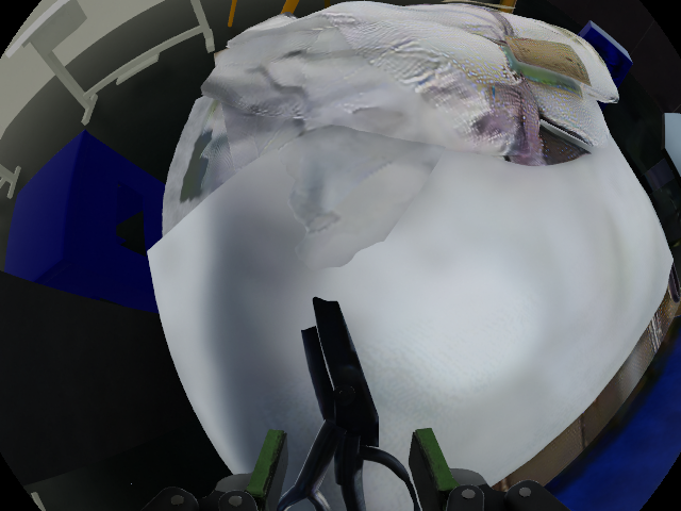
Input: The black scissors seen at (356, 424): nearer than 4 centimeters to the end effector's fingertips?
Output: Yes.
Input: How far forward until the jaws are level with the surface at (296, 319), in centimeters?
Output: 5
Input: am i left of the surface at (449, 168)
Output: Yes.
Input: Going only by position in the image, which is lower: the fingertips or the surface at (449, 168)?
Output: The fingertips.
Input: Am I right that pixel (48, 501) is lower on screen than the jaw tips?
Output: Yes.
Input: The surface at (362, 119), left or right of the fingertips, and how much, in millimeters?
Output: right: 10
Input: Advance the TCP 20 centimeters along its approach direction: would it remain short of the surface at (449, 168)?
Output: No.
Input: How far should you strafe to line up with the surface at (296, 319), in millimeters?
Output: left: 29
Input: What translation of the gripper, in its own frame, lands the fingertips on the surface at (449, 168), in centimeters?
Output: right: 7, up: 14, forward: 7
